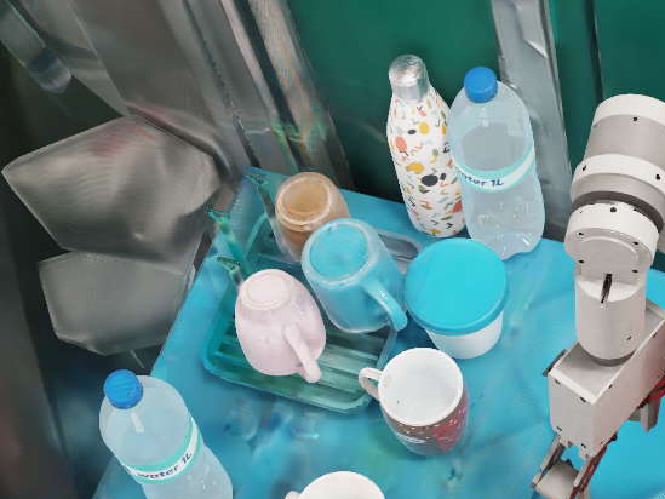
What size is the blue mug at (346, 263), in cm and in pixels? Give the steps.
Actual size ≈ 11.6 cm
Opposite edges: (324, 224), (383, 326)
Apparent size = √((383 − 324)² + (326 − 224)²) = 118 px
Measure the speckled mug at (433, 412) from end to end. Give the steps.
Actual size ≈ 10.9 cm
Opposite edges: (396, 356), (456, 445)
Apparent size = √((456 − 396)² + (445 − 356)²) = 107 px
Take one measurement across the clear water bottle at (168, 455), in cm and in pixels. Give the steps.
Actual size ≈ 7.2 cm
Opposite edges: (134, 478), (200, 435)
Apparent size = √((200 − 134)² + (478 − 435)²) = 79 px
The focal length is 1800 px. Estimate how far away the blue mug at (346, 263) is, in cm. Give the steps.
Distance from the camera = focal length × actual size ÷ apparent size = 1800 × 11.6 ÷ 118 = 176.9 cm
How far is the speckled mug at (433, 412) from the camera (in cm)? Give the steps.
Distance from the camera = focal length × actual size ÷ apparent size = 1800 × 10.9 ÷ 107 = 183.4 cm
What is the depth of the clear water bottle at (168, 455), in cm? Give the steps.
Distance from the camera = focal length × actual size ÷ apparent size = 1800 × 7.2 ÷ 79 = 164.1 cm
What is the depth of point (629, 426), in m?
1.761
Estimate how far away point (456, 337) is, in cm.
175.8
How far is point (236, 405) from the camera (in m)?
1.839
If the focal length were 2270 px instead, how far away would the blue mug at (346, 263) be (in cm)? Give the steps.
Distance from the camera = focal length × actual size ÷ apparent size = 2270 × 11.6 ÷ 118 = 223.2 cm
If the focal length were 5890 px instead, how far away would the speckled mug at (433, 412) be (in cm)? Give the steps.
Distance from the camera = focal length × actual size ÷ apparent size = 5890 × 10.9 ÷ 107 = 600.0 cm
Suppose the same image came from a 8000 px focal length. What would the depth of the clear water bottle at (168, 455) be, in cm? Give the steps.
Distance from the camera = focal length × actual size ÷ apparent size = 8000 × 7.2 ÷ 79 = 729.1 cm
